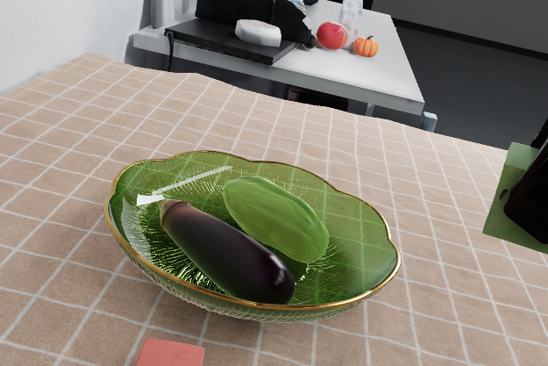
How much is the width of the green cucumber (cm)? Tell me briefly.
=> About 4.9 cm.
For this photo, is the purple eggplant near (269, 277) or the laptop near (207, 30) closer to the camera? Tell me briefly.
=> Going with the purple eggplant.
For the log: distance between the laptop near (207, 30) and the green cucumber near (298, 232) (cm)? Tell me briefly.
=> approx 90.6 cm
